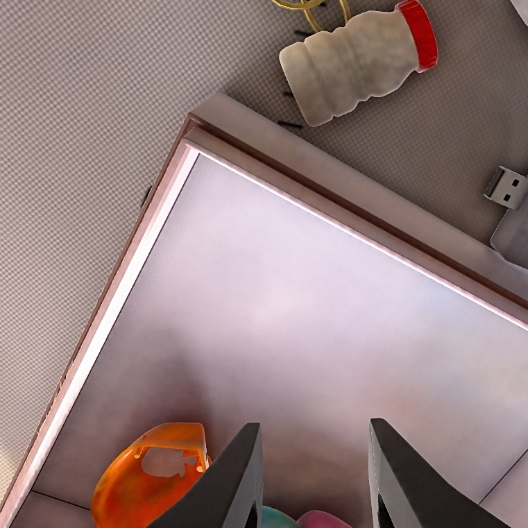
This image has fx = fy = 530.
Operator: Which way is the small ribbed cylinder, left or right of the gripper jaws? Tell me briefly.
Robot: I'd say right.
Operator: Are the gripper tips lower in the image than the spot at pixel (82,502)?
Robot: No.
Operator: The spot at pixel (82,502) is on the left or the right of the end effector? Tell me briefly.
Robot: The spot at pixel (82,502)? left.
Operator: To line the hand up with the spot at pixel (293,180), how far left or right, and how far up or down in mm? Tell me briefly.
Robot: Correction is 4 mm to the left and 45 mm up.
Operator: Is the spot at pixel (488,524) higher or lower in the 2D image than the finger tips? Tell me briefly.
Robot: The spot at pixel (488,524) is lower in the 2D image.
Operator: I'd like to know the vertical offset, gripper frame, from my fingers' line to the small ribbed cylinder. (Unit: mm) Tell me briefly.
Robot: 75 mm up in the tool frame.
